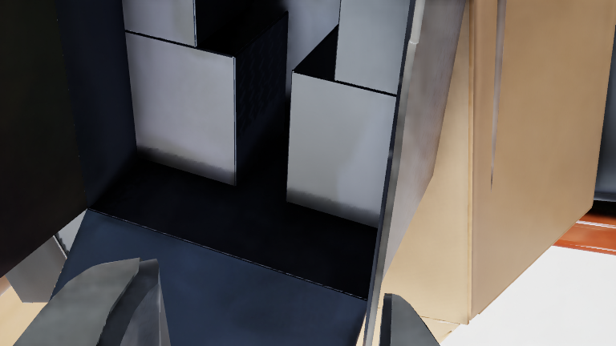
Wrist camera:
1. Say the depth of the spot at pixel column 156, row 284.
Roughly 9.6 centimeters from the viewpoint.
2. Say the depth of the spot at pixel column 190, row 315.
Roughly 20.8 centimeters from the viewpoint.
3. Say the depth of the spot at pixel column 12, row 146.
Roughly 18.6 centimeters from the viewpoint.
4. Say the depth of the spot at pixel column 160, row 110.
Roughly 22.9 centimeters from the viewpoint.
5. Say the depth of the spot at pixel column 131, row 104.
Roughly 23.3 centimeters from the viewpoint.
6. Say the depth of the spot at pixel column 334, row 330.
Roughly 19.8 centimeters from the viewpoint.
